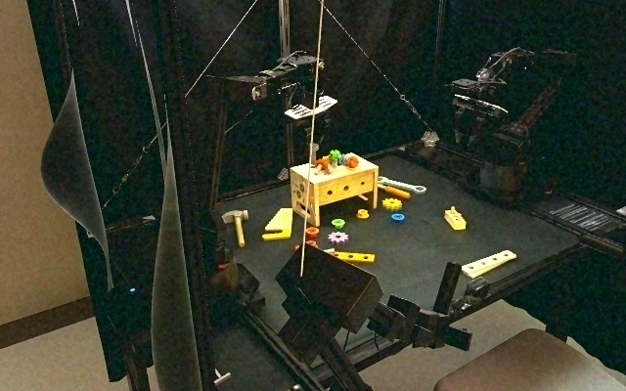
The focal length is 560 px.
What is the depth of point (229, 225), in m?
1.495
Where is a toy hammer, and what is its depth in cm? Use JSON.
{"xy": [238, 218], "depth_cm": 148.7}
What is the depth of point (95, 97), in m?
1.341
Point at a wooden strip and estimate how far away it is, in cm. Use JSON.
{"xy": [466, 268], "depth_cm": 127.2}
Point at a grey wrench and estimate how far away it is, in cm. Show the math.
Position in the image: (395, 184)
Edge pixels: (380, 180), (426, 191)
Size in the image = sqrt((426 - 380)**2 + (191 - 180)**2) = 47 px
Real size ~ 15.0 cm
Depth = focal length * real size / size in the image = 560 * 15.0 / 47 = 178.7 cm
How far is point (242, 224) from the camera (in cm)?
149.9
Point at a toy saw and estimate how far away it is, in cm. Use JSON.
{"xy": [278, 221], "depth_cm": 149.8}
